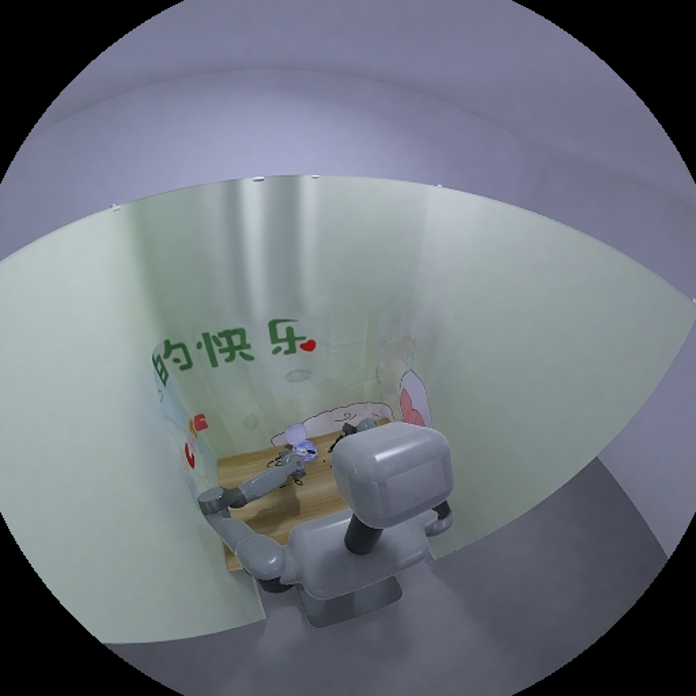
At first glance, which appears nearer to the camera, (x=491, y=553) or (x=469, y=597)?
(x=469, y=597)

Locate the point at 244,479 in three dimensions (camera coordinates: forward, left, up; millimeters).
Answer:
(1150, 523, -660)

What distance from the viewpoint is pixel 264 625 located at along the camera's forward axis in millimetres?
940

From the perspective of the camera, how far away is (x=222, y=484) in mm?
1105

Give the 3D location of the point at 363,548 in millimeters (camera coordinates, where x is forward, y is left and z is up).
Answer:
(426, -31, -402)

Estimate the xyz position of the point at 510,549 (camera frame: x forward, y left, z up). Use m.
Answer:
(1.352, -1.257, -1.563)

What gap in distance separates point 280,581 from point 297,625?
1370 mm

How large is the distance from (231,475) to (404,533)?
1014mm

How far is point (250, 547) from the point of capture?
1.476 feet

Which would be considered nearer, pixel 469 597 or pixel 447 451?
pixel 447 451

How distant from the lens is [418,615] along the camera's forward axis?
104.9cm

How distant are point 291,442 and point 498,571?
71.47 inches

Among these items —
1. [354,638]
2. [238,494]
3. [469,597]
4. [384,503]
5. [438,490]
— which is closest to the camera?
[384,503]

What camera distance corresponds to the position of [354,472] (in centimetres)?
28.6

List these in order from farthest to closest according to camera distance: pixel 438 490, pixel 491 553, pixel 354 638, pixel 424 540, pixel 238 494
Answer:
pixel 491 553 → pixel 354 638 → pixel 238 494 → pixel 424 540 → pixel 438 490

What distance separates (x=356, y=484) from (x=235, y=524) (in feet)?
1.734

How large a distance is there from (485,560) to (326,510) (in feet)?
4.614

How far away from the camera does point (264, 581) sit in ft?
1.290

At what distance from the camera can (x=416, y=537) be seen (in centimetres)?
47.4

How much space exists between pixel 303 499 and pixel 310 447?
0.932 ft

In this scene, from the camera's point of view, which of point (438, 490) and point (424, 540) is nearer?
point (438, 490)

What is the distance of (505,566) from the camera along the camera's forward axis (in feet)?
4.106

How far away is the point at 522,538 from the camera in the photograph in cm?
140.4
